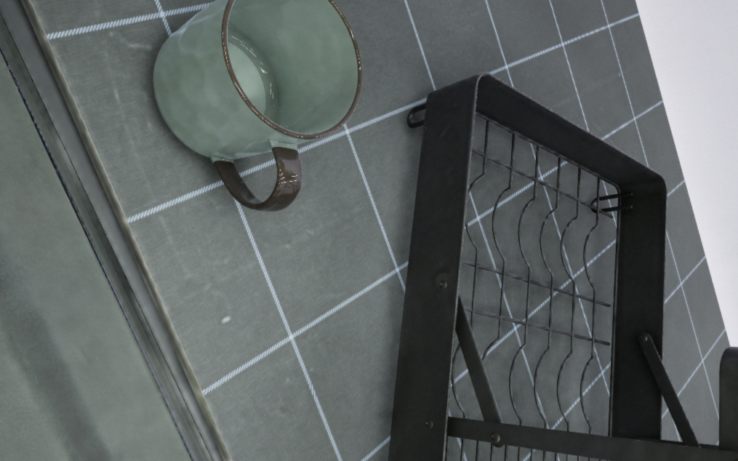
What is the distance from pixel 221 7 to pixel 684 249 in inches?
27.81

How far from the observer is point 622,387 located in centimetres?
65.0

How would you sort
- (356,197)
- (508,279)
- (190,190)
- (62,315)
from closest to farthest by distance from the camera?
1. (62,315)
2. (190,190)
3. (356,197)
4. (508,279)

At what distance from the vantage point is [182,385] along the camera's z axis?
1.343ft

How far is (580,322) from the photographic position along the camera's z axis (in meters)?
0.684

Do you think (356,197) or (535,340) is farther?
(535,340)

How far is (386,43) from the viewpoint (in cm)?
53.7

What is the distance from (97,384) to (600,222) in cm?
53.9

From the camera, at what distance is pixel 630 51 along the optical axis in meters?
0.816

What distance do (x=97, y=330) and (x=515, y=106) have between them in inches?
13.78

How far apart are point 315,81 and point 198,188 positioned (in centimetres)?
9.5

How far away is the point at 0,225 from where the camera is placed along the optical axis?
33.6 cm

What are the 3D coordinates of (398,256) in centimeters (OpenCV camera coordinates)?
(2.2, 1.9, 52.3)

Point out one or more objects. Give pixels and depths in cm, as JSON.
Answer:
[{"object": "grey green cup", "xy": [230, 99], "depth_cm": 34.4}]

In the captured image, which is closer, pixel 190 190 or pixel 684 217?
pixel 190 190

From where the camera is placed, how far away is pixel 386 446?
495 millimetres

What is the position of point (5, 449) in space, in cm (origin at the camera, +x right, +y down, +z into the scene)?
(-17.2, 10.4, 32.6)

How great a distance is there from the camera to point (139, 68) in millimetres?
396
